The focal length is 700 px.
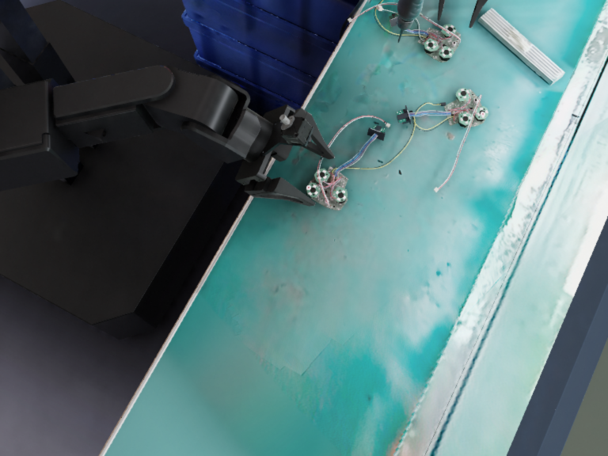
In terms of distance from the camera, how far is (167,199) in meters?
1.47

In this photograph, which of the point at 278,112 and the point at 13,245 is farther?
the point at 13,245

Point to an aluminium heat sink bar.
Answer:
(526, 54)

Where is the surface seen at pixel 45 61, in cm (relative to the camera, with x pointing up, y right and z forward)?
(28.7, -44.5, 120.0)

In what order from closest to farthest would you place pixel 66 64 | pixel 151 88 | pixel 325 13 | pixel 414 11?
pixel 151 88 → pixel 414 11 → pixel 325 13 → pixel 66 64

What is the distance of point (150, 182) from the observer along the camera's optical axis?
4.868 feet

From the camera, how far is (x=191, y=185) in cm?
148.1

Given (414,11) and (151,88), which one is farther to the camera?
(414,11)

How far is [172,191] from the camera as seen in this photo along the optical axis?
4.847 ft

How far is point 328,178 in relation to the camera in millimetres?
936

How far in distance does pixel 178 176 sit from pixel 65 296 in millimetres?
337

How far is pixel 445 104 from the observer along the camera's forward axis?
3.193ft

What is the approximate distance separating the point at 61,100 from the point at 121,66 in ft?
2.54

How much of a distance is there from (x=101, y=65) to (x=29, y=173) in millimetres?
777

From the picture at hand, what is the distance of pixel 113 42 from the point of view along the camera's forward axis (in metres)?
1.59

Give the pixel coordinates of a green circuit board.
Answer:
(339,195)

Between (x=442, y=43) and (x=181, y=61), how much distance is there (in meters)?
0.74

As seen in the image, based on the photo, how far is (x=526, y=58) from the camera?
98.5 centimetres

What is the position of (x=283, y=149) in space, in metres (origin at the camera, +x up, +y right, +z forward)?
(0.097, -0.025, 0.859)
